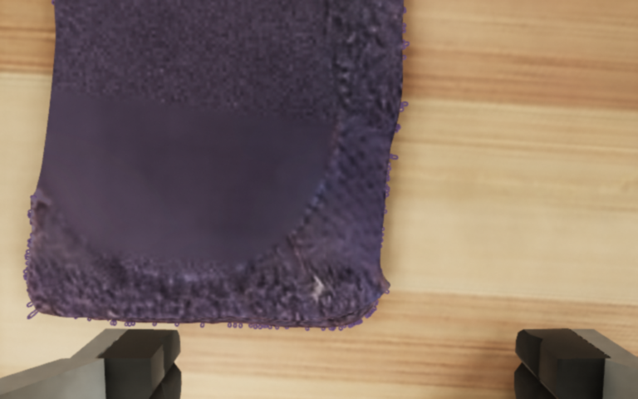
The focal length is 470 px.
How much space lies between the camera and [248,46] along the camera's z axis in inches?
4.99

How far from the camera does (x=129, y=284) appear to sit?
13.4cm

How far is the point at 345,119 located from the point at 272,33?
30mm

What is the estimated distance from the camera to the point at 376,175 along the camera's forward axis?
0.432ft

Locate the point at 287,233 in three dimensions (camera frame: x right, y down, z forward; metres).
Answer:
(-0.009, 0.010, 0.134)

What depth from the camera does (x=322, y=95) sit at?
128 millimetres

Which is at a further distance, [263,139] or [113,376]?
[263,139]

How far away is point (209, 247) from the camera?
13.5cm

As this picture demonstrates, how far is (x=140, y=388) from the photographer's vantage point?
8.4cm

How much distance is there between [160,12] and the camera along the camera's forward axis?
0.126 metres

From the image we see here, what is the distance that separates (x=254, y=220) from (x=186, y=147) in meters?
0.028

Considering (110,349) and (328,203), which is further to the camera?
(328,203)

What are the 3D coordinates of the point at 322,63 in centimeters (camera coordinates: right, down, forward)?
(0.1, -3.6, 12.6)

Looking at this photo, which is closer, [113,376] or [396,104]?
[113,376]

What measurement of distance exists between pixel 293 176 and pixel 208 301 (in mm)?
43

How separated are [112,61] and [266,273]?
0.071 meters

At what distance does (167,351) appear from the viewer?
0.094 meters

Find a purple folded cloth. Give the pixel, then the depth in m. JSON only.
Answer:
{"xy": [193, 220], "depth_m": 0.134}
